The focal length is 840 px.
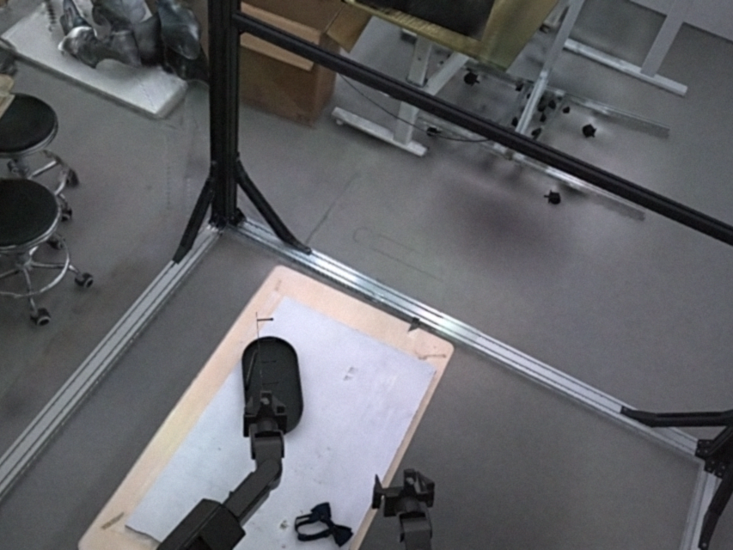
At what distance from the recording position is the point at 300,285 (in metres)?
2.562

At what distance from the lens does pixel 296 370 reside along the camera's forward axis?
2.346 m

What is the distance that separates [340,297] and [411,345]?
0.262m

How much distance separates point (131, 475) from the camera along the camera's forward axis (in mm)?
2127

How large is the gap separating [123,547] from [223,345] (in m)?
0.613

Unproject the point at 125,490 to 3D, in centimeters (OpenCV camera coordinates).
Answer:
(-59.8, 53.5, 210.3)

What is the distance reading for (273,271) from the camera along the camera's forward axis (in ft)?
8.471

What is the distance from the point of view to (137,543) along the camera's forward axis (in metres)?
2.027

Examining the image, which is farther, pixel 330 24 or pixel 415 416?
pixel 330 24

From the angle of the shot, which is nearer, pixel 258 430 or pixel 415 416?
pixel 258 430

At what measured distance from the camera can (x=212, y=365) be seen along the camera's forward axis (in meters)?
2.352

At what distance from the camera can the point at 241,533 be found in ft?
5.861

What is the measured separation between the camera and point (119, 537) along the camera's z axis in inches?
79.92

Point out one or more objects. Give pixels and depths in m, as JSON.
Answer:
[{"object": "dark navy bow tie", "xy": [340, 533], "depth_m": 2.073}]

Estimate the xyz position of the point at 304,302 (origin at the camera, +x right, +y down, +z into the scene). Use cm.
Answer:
(-18.6, 8.4, 252.5)

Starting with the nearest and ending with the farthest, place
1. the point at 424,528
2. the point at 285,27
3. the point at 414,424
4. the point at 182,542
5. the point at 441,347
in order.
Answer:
the point at 182,542 < the point at 424,528 < the point at 414,424 < the point at 441,347 < the point at 285,27

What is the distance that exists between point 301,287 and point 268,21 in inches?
57.74

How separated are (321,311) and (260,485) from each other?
0.774 m
